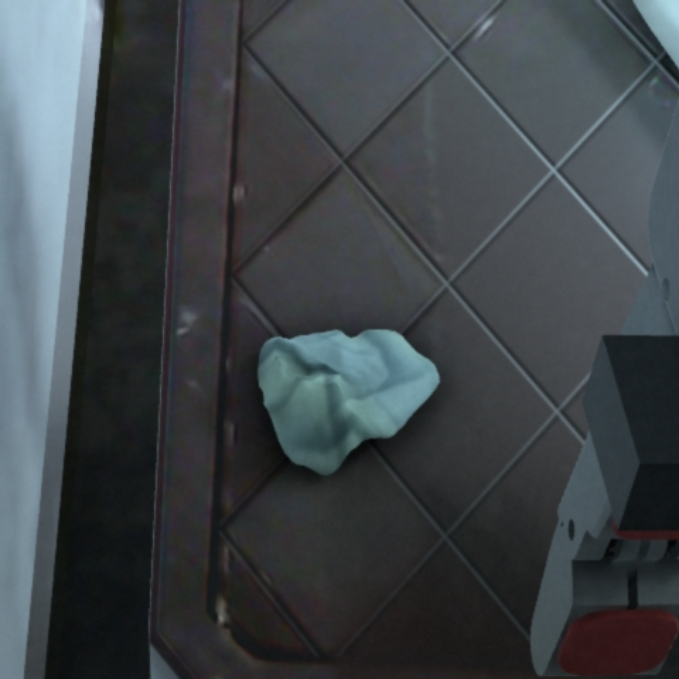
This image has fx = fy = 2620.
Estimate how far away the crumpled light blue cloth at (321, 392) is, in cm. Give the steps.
True size ~ 6.2 cm
Edges: (273, 423), (406, 340)
Size in pixels = sqrt((406 - 273)**2 + (423 - 340)**2) = 157 px
Depth = focal length * true size / size in pixels = 2620 * 6.2 / 157 = 103.5 cm
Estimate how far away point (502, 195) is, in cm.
103.1
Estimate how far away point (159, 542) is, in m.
0.96
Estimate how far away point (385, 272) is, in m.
1.01
